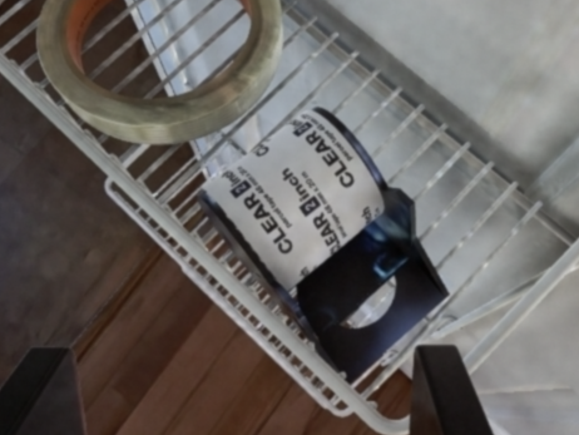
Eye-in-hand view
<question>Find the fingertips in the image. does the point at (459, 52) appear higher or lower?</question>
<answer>In the image, the point at (459, 52) appears higher than the fingertips.</answer>
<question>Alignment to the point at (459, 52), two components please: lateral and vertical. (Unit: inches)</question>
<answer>2.7 inches to the right and 2.0 inches up to line up with the point at (459, 52).</answer>
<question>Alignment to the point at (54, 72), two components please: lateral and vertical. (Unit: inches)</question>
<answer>3.7 inches to the left and 1.6 inches up to line up with the point at (54, 72).</answer>
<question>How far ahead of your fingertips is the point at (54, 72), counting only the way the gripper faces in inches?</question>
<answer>Around 6.8 inches to go.</answer>
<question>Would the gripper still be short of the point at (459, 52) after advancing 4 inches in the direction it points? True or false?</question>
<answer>True</answer>
